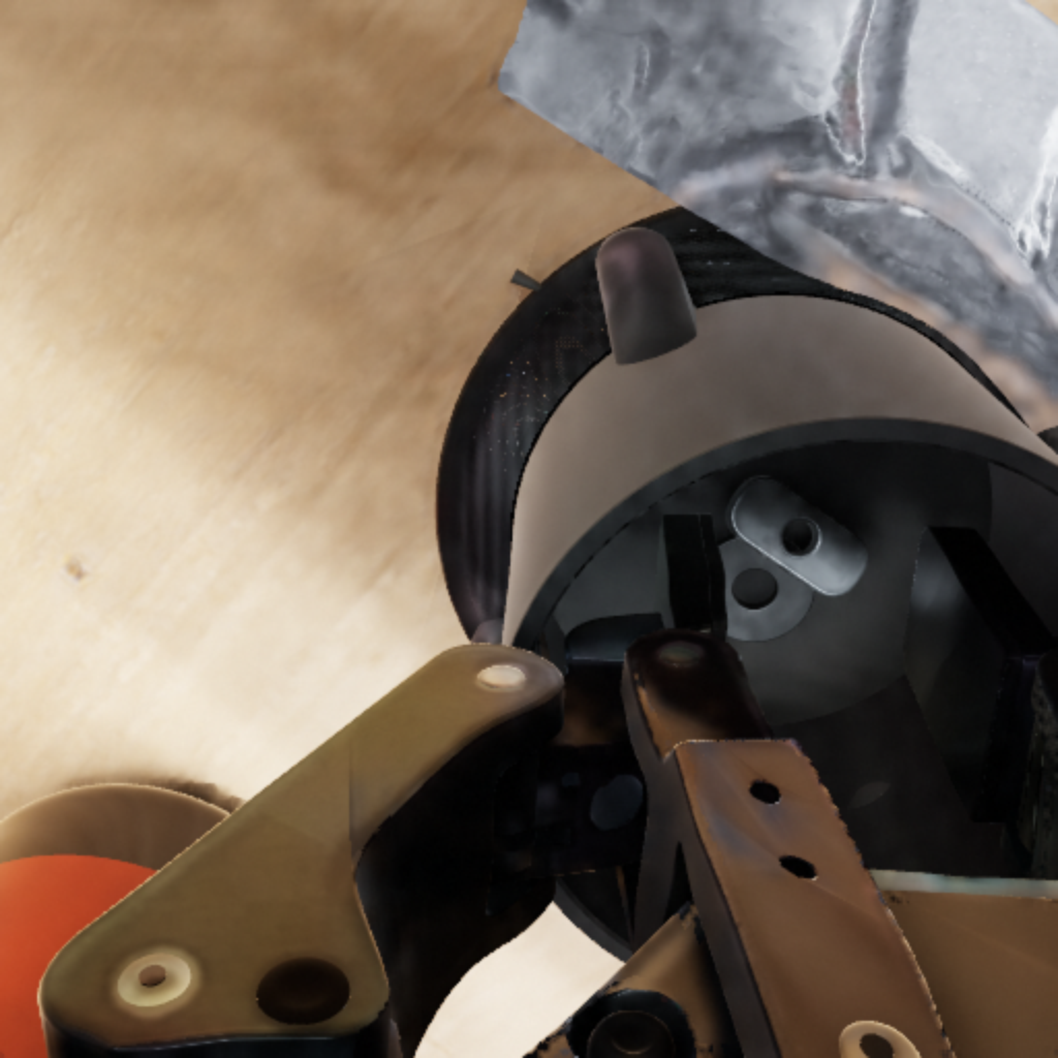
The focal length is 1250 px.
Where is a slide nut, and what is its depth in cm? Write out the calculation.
Position in the image: (823, 556)
Edge pixels: (735, 493), (859, 579)
Span in the image = √((859 - 735)² + (579 - 493)²) = 151 px
Actual span ≈ 2.5 cm
Depth = focal length · actual span / span in the image = 1250 · 2.5 / 151 = 20.7 cm
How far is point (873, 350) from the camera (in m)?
0.15
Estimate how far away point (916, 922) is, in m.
0.10
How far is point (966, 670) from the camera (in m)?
0.15
